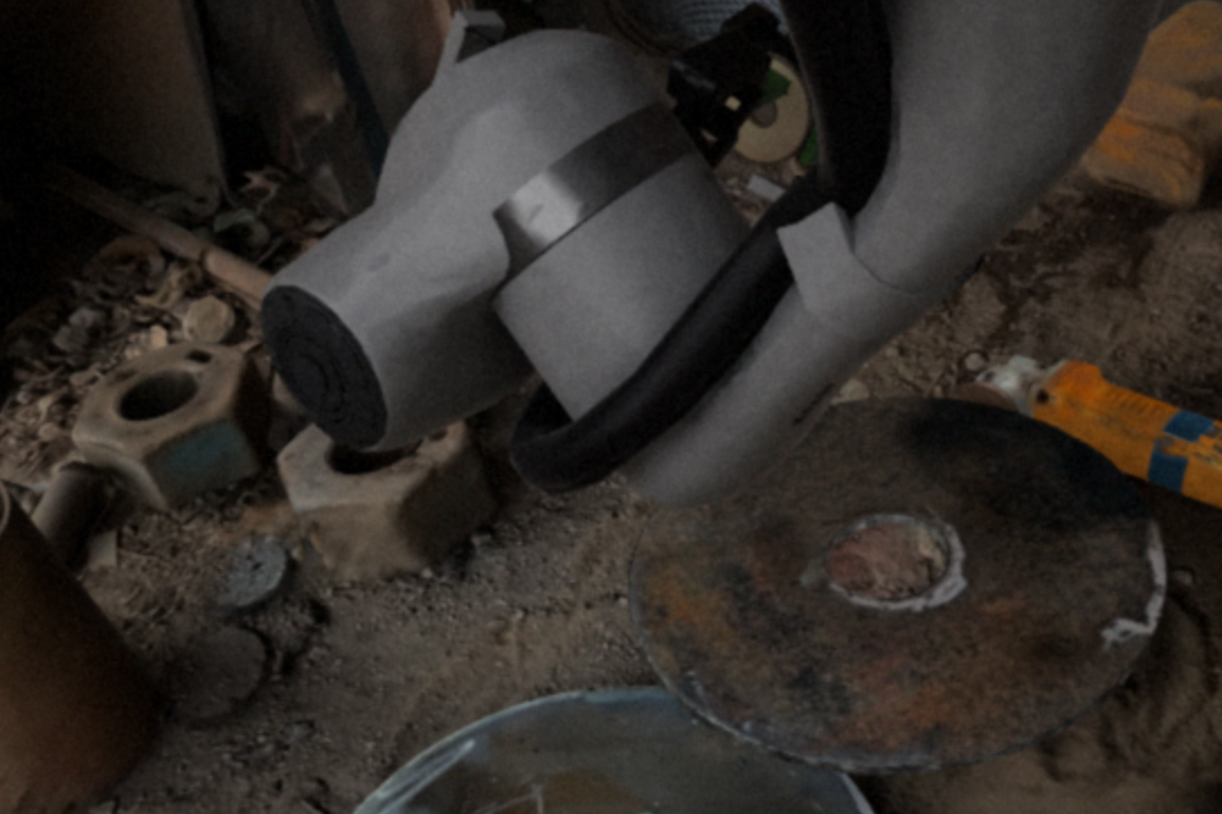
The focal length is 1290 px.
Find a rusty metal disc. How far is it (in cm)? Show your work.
Location: (1013, 603)
Endpoints: (627, 585), (1167, 585)
Size in the image = 1167 - 627 = 540 px
Actual size ~ 36.8 cm
Distance = focal length * actual size / size in the image = 1290 * 36.8 / 540 = 87.9 cm
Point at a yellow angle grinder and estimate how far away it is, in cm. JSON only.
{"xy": [1083, 412], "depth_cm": 105.6}
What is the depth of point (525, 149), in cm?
42.9
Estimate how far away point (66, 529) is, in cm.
113.6
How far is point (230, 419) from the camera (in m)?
1.150
